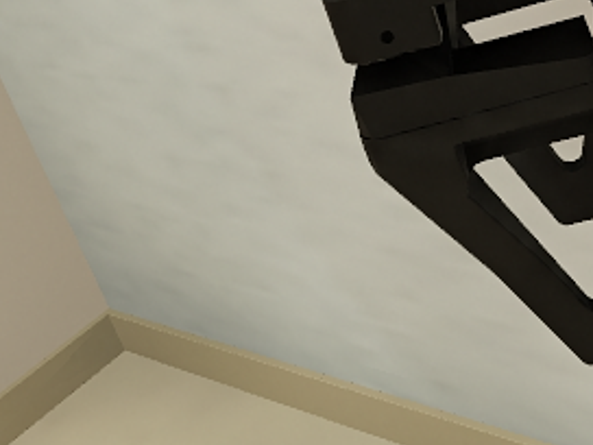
Q: Checking: how far is the surface at (112, 365) from the surface at (306, 378), in metres? Reply in plain English.
A: Between the surface at (112, 365) and the surface at (306, 378), the distance is 0.44 m.
Q: Which of the surface at (97, 443) or the surface at (563, 112) is the shorter distance from the camera? Reply in plain English.
A: The nearer to the camera, of the surface at (97, 443) and the surface at (563, 112), is the surface at (563, 112).
Q: How far away from the viewer does the surface at (526, 243) sit, in metres? Reply in plain English.
A: Measured from the camera, the surface at (526, 243) is 0.28 m away.
Q: Am I right that the surface at (112, 365) is closer to the camera than the surface at (306, 378), or not?
A: no
Q: Does the surface at (343, 426) appear closer to the camera than the surface at (116, 378) in this picture?
A: yes
Q: What is the Euclidean distance between the surface at (563, 112) and the surface at (97, 443), in metres? Reply in plain English.
A: Between the surface at (563, 112) and the surface at (97, 443), the distance is 1.75 m.
